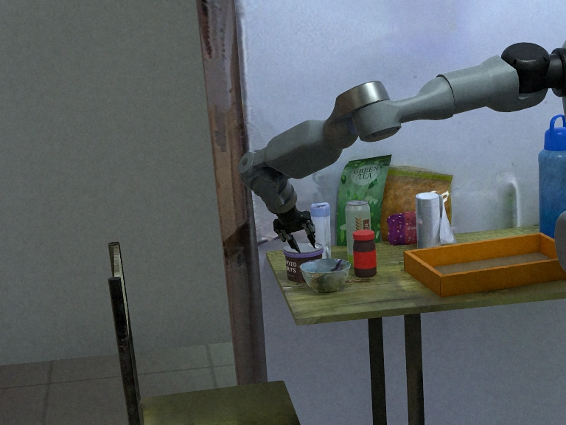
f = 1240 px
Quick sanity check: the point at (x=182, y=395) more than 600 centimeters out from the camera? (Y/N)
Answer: N.
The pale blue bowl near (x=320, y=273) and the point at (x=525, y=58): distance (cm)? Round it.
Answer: I get 74 centimeters.
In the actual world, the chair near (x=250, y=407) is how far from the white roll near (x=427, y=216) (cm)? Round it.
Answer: Somewhere around 68 centimeters.
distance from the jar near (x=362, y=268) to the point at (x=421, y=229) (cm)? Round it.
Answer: Approximately 25 centimeters.
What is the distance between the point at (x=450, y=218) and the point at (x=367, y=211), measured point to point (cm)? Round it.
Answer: Around 33 centimeters, point to point.
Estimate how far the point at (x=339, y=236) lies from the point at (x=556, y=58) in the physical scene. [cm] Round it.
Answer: Roughly 99 centimeters in a straight line.
